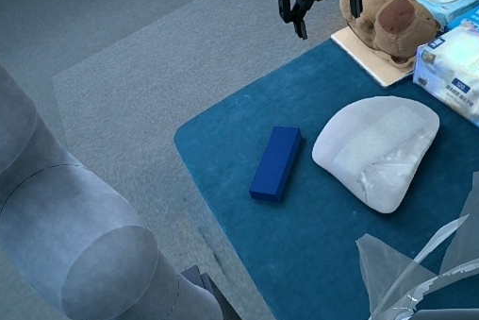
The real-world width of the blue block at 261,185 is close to 56 millimetres.
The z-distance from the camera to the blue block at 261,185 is 767 millimetres.
